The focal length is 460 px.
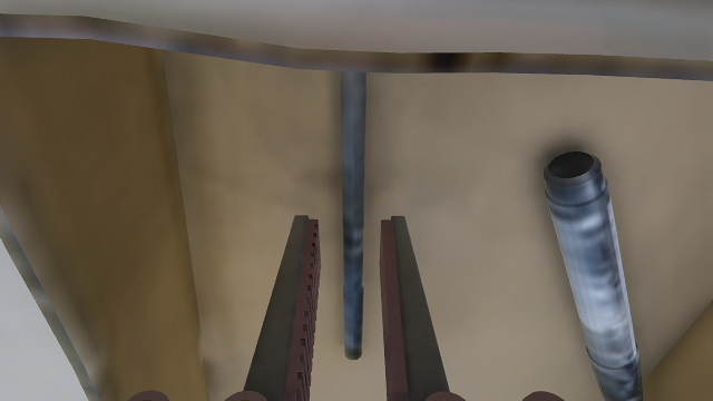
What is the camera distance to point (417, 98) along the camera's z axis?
140 millimetres

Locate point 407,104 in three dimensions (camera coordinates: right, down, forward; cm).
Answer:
(1.6, -3.0, 14.1)

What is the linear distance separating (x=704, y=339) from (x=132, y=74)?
0.24m

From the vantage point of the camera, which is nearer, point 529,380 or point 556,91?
point 556,91

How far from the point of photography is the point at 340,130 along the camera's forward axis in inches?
5.78

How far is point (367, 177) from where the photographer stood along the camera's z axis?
0.16 m

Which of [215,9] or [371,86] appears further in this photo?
[371,86]

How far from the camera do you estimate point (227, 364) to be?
0.23 metres

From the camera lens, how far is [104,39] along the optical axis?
2.44 inches

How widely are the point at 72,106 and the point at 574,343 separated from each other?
0.716ft

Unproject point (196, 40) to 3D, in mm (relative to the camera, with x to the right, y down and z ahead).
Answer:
(-22, -22, 62)

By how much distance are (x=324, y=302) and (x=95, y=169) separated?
0.11 metres

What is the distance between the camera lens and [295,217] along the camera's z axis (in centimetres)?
13.7

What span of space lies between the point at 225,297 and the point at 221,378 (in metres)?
0.06

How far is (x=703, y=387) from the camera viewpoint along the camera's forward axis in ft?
0.64

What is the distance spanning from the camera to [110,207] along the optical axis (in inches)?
4.54

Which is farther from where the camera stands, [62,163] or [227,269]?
[227,269]

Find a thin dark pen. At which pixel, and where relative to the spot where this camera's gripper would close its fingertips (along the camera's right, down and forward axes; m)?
[353, 331], offset (0.001, 0.042, 0.053)
